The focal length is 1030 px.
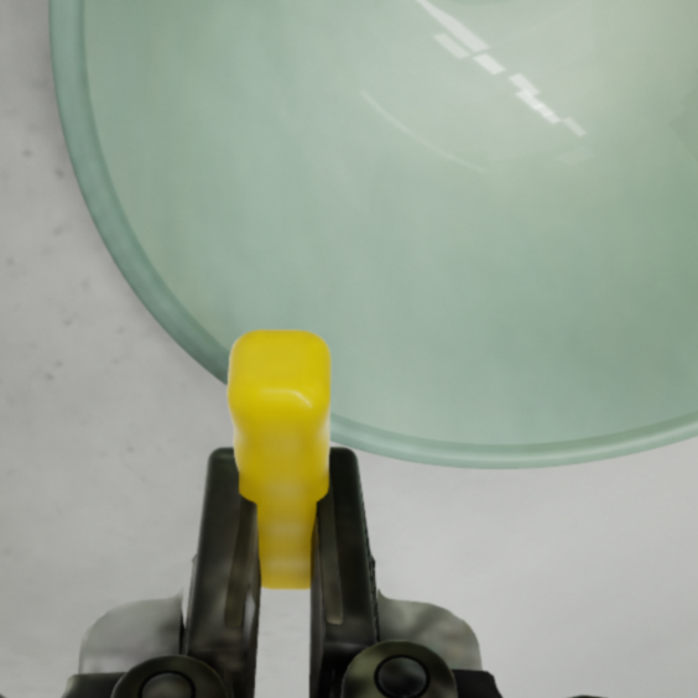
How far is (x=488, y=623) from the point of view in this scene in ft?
1.299

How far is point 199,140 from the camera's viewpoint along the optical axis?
187 millimetres

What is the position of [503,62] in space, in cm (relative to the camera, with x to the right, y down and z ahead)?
(3.4, -6.4, 23.2)

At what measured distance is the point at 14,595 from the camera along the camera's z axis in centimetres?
34.3

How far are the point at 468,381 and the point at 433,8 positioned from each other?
82 millimetres

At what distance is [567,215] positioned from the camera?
0.231 m

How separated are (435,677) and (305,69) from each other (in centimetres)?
14.5

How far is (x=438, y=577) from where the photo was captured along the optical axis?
372 mm

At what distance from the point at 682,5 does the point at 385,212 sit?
3.01 inches

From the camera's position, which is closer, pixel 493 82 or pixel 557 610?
pixel 493 82

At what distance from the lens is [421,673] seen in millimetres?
103

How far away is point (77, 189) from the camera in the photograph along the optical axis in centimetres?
24.7

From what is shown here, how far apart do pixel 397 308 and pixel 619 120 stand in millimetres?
68

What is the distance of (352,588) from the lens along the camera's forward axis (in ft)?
0.381

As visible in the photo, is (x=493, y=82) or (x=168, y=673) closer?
(x=168, y=673)

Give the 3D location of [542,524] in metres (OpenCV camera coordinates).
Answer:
(0.067, 0.061, 0.361)

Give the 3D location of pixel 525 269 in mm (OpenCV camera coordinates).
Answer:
(38, -17, 226)

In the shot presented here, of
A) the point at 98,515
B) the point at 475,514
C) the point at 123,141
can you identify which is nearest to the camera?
the point at 123,141

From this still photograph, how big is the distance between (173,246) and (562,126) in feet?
0.347

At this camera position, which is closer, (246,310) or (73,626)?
(246,310)

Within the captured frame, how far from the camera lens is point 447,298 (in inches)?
8.65

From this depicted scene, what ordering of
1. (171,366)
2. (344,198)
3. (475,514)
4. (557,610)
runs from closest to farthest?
(344,198)
(171,366)
(475,514)
(557,610)

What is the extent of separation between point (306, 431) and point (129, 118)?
0.070 metres
